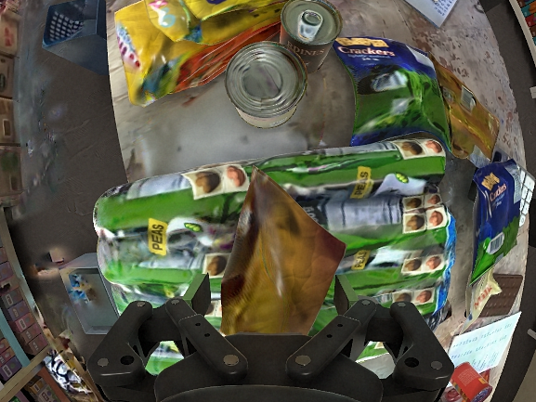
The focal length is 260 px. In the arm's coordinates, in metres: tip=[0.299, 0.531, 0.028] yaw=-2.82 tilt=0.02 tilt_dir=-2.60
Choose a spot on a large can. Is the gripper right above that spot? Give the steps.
Large can: at (281, 71)
Spot straight below the gripper: (272, 279)
Offset right in the image ≈ 0.007 m
Offset up in the image ≈ 0.164 m
Image right, in the arm's axes = (cos(yaw), sin(yaw)) = (cos(-2.82), sin(-2.82)) = (-0.949, -0.316)
Image up, in the arm's axes = (-sin(yaw), cos(yaw)) = (0.316, -0.949)
Move = offset right × image right + offset up × image up = 0.007 × (-0.949, -0.316) + 0.164 × (0.316, -0.949) = (0.045, -0.158) m
Goal = tip + move = (0.299, 0.531) + (0.045, -0.158) = (0.344, 0.373) m
Length of the move = √(0.045² + (-0.158)²) = 0.164 m
Lined up (within 0.02 m)? 0.164 ≥ 0.02, so no
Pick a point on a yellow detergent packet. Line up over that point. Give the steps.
Yellow detergent packet: at (146, 58)
Spot straight below the gripper: (272, 279)
Offset right in the image ≈ -0.124 m
Offset up in the image ≈ 0.190 m
Image right, in the arm's axes = (cos(yaw), sin(yaw)) = (cos(-2.82), sin(-2.82)) = (-0.949, -0.316)
Image up, in the arm's axes = (-sin(yaw), cos(yaw)) = (0.316, -0.949)
Move = offset right × image right + offset up × image up = -0.124 × (-0.949, -0.316) + 0.190 × (0.316, -0.949) = (0.178, -0.141) m
Goal = tip + move = (0.299, 0.531) + (0.178, -0.141) = (0.477, 0.390) m
Length of the move = √(0.178² + (-0.141)²) = 0.227 m
Lined up before moving (within 0.02 m)? 0.227 ≥ 0.02, so no
